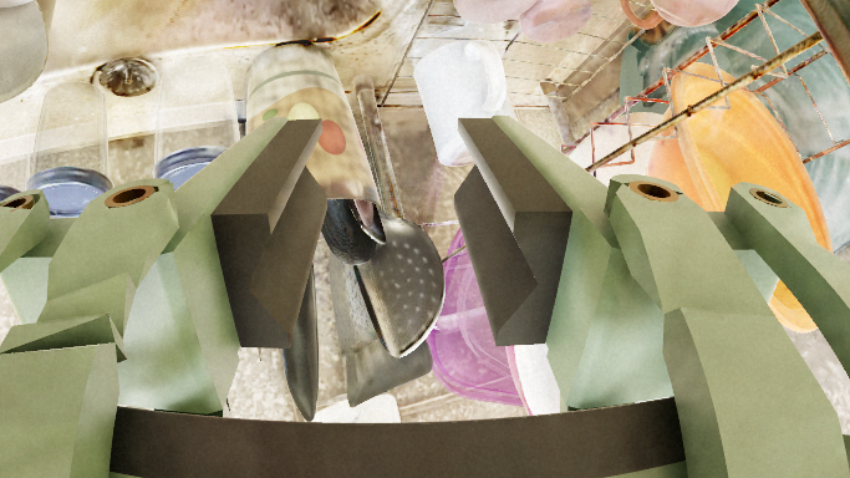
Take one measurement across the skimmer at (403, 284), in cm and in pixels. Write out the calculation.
Real size ≈ 11.5 cm
Endpoints: (377, 209), (423, 339)
Size in pixels = √((423 − 377)² + (339 − 209)²) = 138 px
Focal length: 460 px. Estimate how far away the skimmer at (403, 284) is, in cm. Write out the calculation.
Depth = focal length × real size ÷ size in pixels = 460 × 11.5 ÷ 138 = 38.3 cm
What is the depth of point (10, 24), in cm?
27.0
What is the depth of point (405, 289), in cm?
37.0
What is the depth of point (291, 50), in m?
0.375
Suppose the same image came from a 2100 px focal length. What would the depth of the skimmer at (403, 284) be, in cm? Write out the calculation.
Depth = focal length × real size ÷ size in pixels = 2100 × 11.5 ÷ 138 = 175.0 cm
